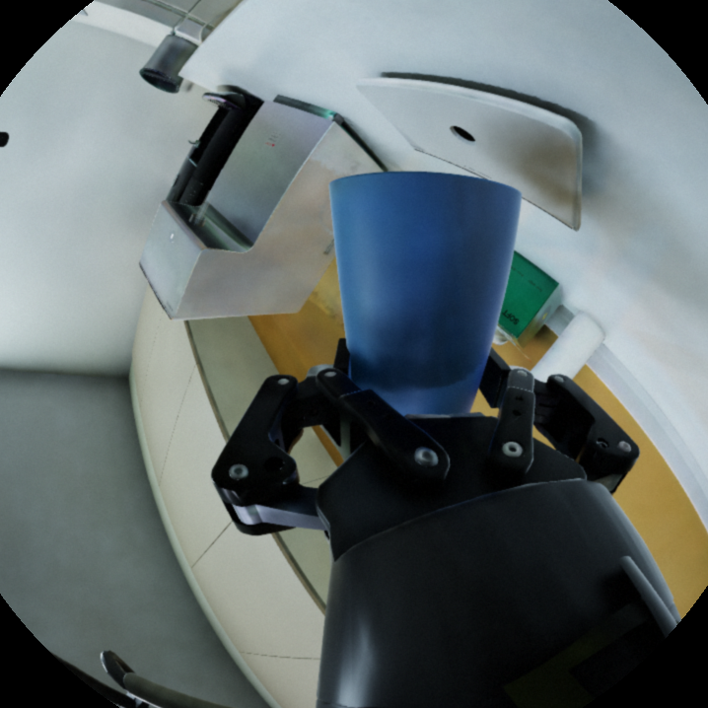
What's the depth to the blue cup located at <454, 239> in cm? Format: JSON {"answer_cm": 8.8}
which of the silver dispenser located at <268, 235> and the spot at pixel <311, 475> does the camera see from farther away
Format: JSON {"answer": "spot at pixel <311, 475>"}
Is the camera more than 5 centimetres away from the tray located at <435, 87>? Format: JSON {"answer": true}
